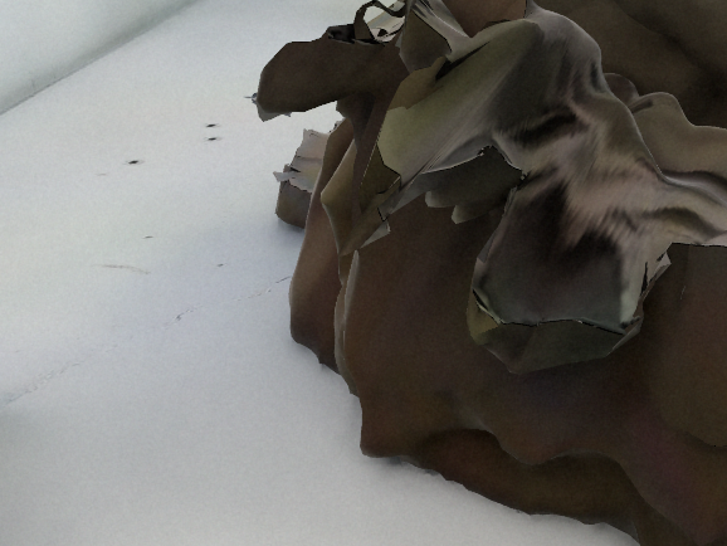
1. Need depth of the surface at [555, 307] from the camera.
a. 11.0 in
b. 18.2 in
b
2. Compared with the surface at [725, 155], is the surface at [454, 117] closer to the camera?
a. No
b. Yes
b
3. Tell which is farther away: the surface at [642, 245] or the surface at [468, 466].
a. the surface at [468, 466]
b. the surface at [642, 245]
a
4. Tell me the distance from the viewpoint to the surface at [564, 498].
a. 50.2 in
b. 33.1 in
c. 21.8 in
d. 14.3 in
c
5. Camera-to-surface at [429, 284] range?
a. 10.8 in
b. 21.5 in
b
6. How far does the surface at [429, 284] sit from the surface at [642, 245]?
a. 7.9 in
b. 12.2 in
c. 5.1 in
c
